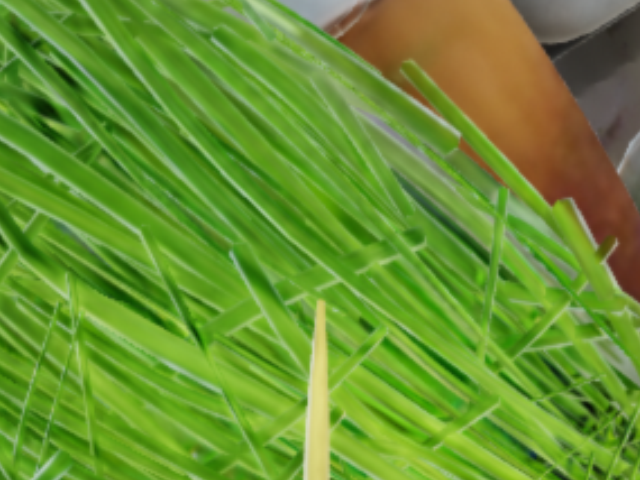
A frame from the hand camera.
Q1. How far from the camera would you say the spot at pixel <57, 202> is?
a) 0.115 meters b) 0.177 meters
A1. a

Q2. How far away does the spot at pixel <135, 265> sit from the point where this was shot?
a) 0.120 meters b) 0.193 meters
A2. a

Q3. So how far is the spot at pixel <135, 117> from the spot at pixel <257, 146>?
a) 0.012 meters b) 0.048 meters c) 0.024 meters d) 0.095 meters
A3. c

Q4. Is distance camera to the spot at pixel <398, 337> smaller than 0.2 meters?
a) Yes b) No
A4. a

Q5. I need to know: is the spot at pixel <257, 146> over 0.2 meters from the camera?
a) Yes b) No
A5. b

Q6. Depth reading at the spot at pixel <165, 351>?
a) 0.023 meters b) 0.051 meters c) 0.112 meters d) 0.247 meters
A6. c

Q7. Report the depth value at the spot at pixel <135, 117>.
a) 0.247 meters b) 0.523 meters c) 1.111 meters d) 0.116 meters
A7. d

